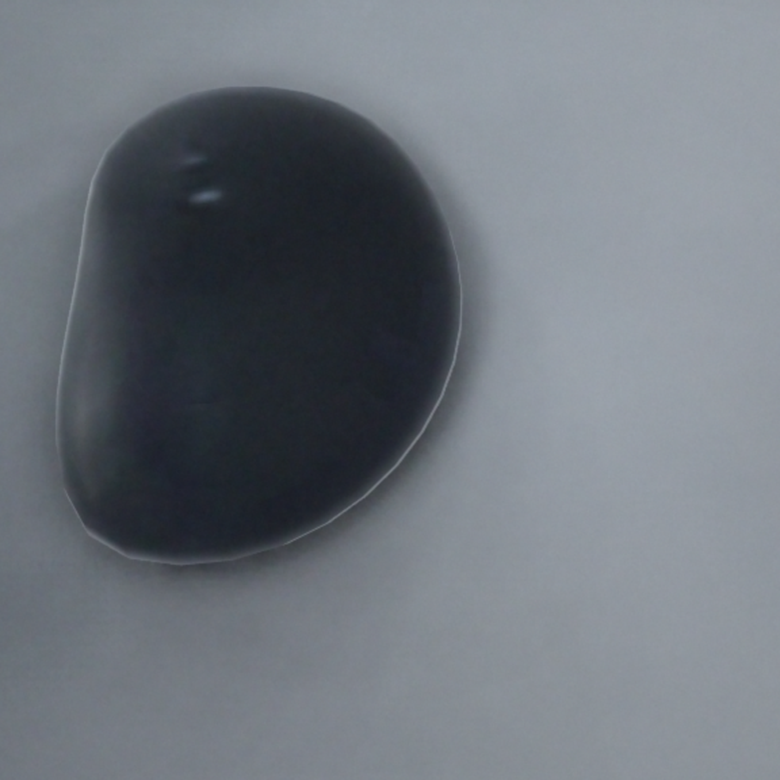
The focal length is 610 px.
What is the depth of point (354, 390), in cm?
9.7
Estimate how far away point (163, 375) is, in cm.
8.8
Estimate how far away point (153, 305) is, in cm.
9.1
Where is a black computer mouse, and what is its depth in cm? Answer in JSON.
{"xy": [210, 397], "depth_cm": 8.8}
